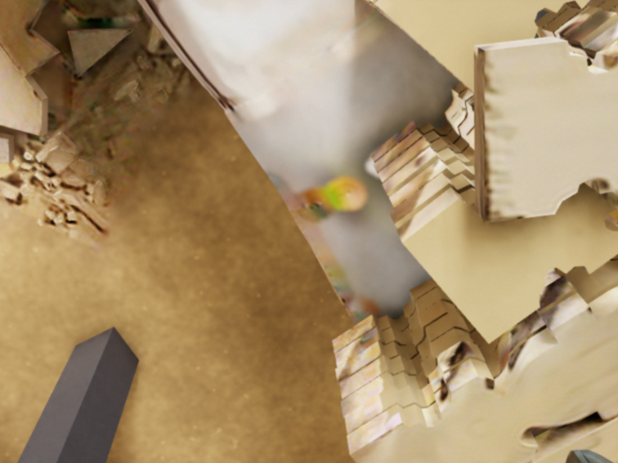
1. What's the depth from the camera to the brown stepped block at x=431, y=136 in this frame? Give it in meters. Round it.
0.33 m.
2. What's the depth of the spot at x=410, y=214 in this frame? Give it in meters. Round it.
0.28 m.
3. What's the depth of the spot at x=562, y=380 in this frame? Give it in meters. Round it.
0.30 m.
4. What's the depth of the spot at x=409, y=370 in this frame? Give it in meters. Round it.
0.35 m.
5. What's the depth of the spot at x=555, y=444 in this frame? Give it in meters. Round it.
0.32 m.
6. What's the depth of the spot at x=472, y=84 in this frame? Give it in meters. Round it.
0.28 m.
